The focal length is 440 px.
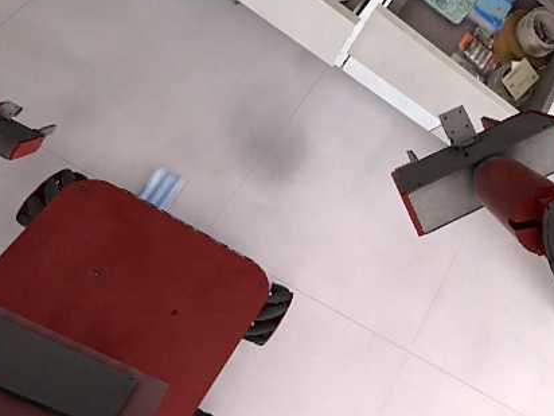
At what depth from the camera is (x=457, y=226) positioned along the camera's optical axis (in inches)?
65.88

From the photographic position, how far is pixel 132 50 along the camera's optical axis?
163.5cm

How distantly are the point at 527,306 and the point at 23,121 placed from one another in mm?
1831

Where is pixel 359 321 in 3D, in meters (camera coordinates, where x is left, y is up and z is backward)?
(-0.322, -0.394, -1.635)

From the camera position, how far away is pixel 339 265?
5.382 feet

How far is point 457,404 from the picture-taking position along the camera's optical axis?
164.1 cm

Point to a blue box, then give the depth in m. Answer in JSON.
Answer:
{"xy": [496, 7], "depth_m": 0.797}

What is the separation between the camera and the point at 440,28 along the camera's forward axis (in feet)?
2.73

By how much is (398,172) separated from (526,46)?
610 millimetres

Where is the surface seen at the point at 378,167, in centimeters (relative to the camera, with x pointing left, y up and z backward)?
(-40.1, 14.9, -166.5)

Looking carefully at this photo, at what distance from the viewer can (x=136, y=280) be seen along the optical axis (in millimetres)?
1278

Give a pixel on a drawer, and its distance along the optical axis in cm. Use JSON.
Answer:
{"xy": [297, 7], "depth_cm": 77.4}

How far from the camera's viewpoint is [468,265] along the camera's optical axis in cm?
166.8

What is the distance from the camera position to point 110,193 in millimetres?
1284

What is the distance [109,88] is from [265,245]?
69.1cm
